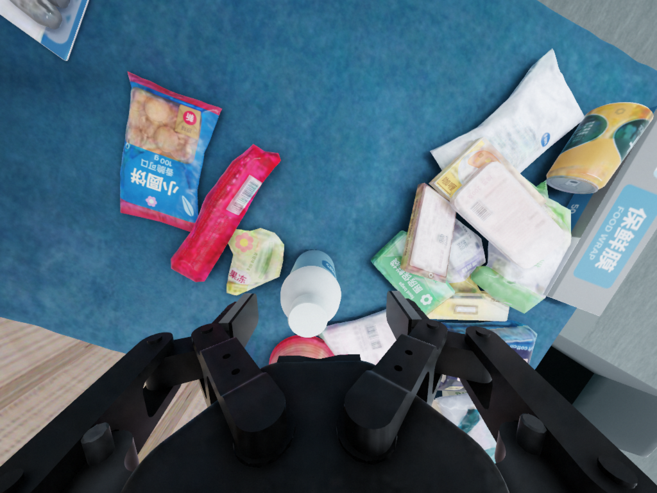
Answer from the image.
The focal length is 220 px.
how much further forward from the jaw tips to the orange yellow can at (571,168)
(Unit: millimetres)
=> Approximately 158 mm.
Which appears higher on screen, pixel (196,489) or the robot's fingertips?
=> The robot's fingertips.
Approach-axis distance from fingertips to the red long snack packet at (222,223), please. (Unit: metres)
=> Approximately 0.160 m.
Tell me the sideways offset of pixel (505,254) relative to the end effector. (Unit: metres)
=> Right 0.244 m.
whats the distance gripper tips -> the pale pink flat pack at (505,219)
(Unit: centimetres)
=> Approximately 27.4 cm.
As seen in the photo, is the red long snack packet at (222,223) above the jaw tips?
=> Yes.
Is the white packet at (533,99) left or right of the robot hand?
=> Right.
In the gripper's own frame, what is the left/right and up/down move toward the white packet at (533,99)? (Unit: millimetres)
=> Right 271 mm / up 196 mm.
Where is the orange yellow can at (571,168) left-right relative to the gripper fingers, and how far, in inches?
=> Right 12.8 in.
